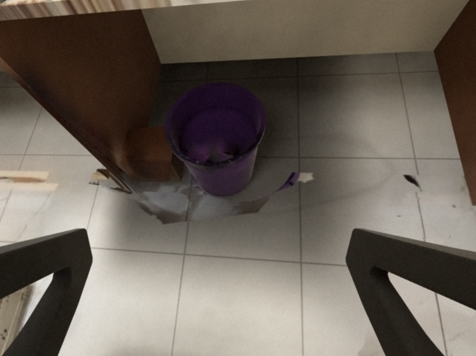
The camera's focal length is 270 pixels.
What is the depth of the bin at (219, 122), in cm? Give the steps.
True size ≈ 33.9 cm
Edges: (198, 183), (227, 82)
Size in pixels = √((227 - 198)² + (183 - 82)²) = 105 px
Distance from the camera = focal length · true size / size in pixels = 270 · 33.9 / 105 = 87.2 cm
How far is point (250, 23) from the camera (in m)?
1.134
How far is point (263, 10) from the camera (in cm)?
107.9
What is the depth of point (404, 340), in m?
0.073
